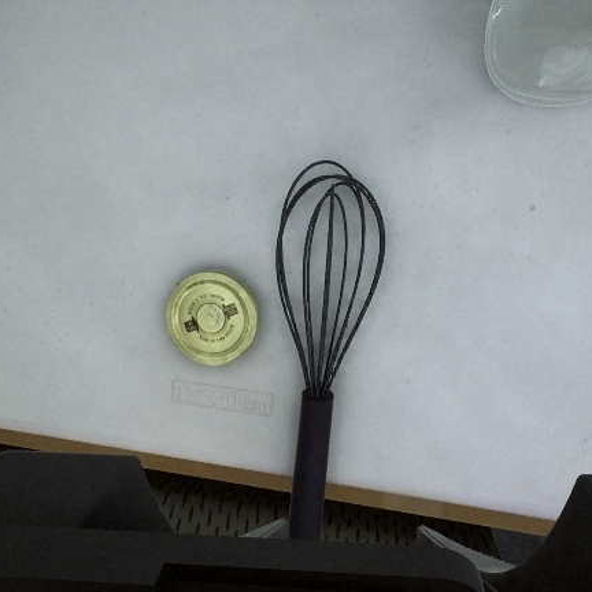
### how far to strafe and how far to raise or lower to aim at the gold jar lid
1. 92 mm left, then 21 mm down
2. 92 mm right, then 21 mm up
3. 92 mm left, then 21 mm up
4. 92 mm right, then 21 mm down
3

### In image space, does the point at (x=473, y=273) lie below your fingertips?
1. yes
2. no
2

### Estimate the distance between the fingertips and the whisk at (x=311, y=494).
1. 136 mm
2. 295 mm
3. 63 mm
1

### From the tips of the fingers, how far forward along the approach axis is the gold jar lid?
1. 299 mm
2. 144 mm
2

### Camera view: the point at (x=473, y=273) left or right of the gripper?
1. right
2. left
1

